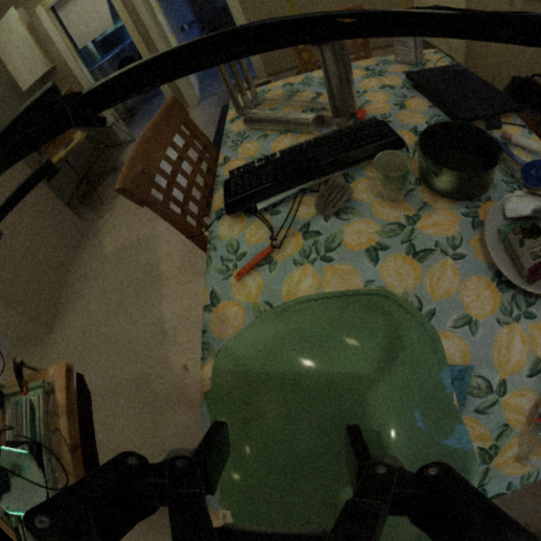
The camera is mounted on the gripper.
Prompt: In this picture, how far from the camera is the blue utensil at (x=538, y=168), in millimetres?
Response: about 427 mm

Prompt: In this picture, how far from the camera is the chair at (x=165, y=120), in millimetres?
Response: about 756 mm

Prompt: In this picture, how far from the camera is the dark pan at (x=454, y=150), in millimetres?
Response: about 550 mm

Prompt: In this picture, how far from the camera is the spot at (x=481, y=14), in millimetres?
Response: about 26 mm

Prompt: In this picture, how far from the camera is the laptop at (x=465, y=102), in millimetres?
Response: about 570 mm

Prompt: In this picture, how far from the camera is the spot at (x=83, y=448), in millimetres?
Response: about 485 mm

